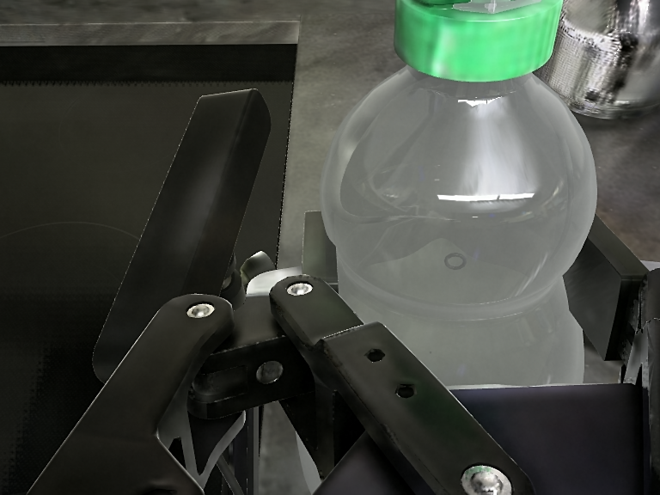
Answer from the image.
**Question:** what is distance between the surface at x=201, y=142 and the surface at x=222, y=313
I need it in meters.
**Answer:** about 0.230 m

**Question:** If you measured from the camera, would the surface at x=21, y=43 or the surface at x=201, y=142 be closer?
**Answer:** the surface at x=201, y=142

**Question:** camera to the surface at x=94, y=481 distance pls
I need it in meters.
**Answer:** about 0.082 m

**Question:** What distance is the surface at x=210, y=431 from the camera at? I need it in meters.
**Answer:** about 0.122 m

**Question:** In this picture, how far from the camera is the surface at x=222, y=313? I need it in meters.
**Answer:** about 0.117 m

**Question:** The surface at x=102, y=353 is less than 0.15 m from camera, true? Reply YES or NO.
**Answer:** NO

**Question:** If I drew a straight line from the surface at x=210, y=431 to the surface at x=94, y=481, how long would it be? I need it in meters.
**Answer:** about 0.041 m

